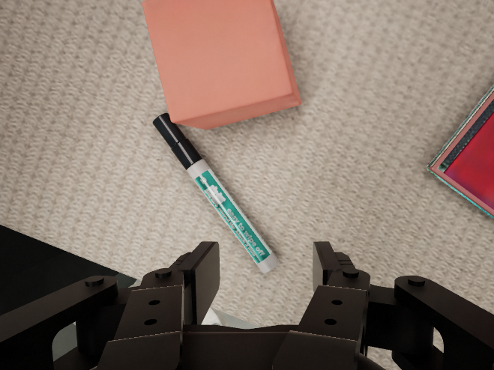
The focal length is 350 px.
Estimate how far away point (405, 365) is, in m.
0.10
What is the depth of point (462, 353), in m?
0.08
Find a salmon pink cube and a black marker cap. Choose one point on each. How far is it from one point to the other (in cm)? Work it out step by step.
Salmon pink cube: pixel (238, 47), depth: about 20.3 cm
Black marker cap: pixel (181, 151), depth: about 26.4 cm
Difference in the image plane: about 7.6 cm
Depth difference = 26.4 - 20.3 = 6.1 cm
Total distance = sqrt(difference in the image plane^2 + depth difference^2) = sqrt(7.6^2 + 6.1^2) = 9.7 cm
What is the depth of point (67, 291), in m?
0.10
